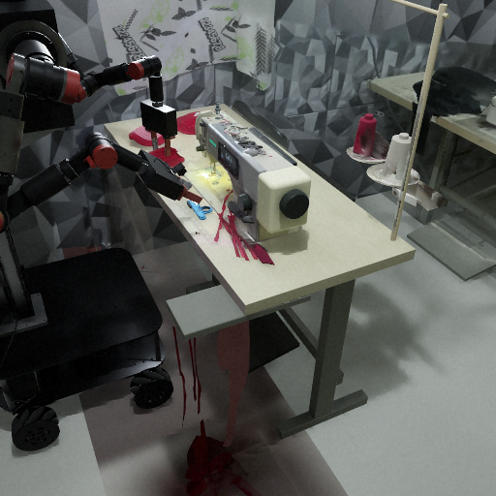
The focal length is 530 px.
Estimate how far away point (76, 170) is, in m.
1.21
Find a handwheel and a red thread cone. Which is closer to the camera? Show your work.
Handwheel: pixel (290, 204), depth ≈ 130.9 cm
Red thread cone: pixel (362, 137), depth ≈ 152.8 cm
Compare the depths: 130.9 < 152.8
Closer to the camera: handwheel
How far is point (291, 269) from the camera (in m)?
1.38
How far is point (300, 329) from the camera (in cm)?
200.8
